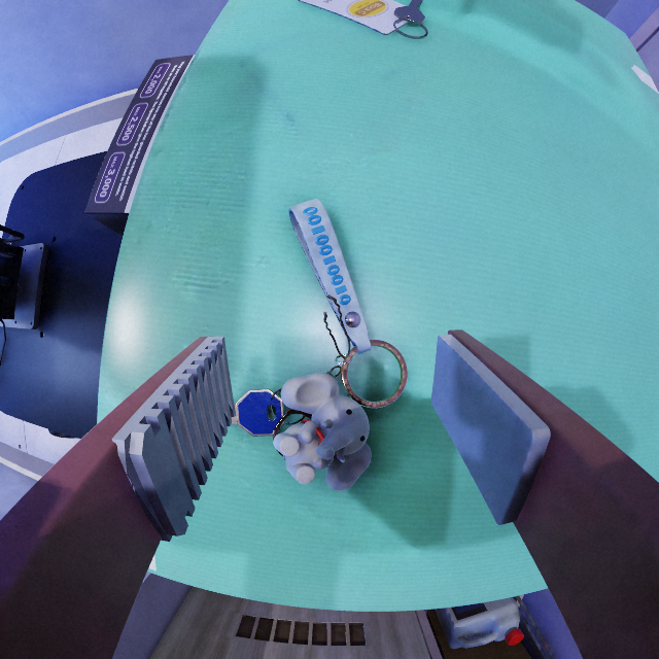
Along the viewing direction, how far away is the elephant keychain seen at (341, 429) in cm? Its depth is about 12.5 cm.
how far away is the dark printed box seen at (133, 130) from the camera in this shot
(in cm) 16.1 cm.
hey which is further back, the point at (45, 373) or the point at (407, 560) Probably the point at (45, 373).
